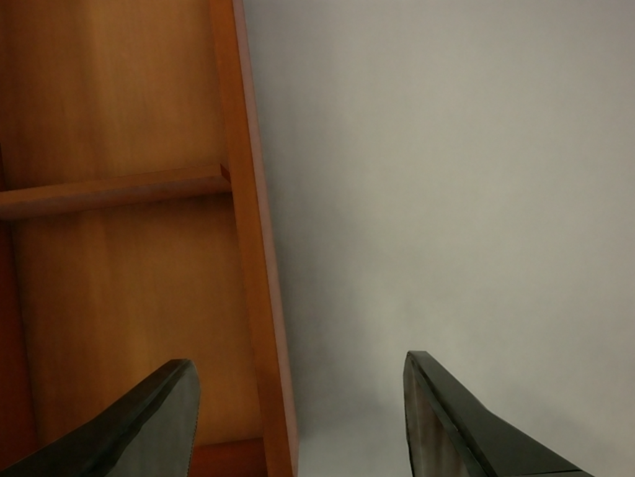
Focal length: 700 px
point [500, 394] or point [263, 317] in front = point [263, 317]
point [386, 87] camera distance (cm) = 24.1
point [150, 35] distance to camera (cm) = 22.8
depth of point [484, 159] (cm) = 24.1
point [288, 11] depth (cm) = 24.1
